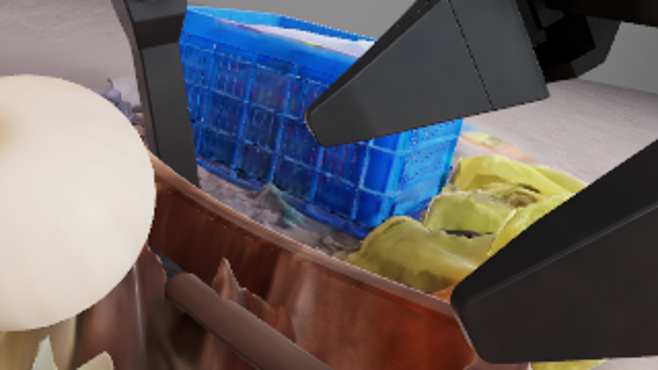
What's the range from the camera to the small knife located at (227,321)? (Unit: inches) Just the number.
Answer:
10.4
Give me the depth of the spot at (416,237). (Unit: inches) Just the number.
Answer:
34.2
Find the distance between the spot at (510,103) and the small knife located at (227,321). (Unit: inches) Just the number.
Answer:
5.8
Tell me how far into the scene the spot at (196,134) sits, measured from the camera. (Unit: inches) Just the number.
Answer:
45.2
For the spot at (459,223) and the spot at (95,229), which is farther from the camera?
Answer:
spot at (459,223)
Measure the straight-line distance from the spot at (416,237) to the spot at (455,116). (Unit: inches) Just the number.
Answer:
27.7
